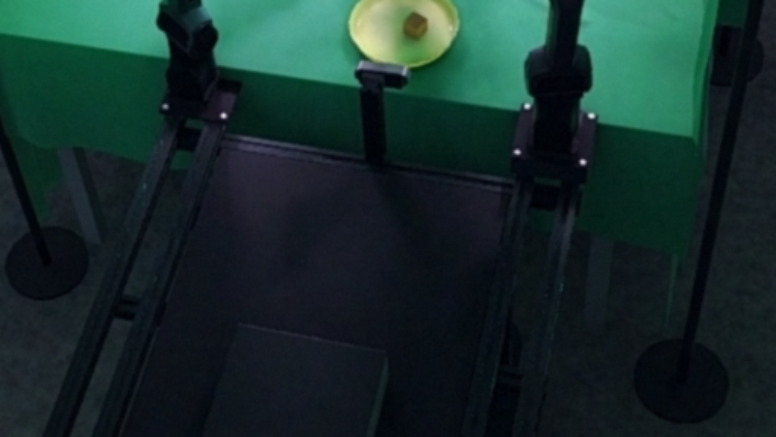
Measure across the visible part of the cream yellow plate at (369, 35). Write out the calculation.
Actual size ≈ 18.3 cm
Edge pixels: (350, 25), (457, 25)
Size in the image = 457 − 350 = 107 px
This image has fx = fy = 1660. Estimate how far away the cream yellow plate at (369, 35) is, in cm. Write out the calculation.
Depth = focal length × actual size / size in the image = 1660 × 18.3 / 107 = 283.9 cm
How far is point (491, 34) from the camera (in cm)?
280.5
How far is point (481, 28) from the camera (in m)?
2.81
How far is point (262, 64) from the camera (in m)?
2.81
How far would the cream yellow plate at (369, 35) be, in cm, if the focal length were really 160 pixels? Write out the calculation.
Depth = focal length × actual size / size in the image = 160 × 18.3 / 107 = 27.4 cm
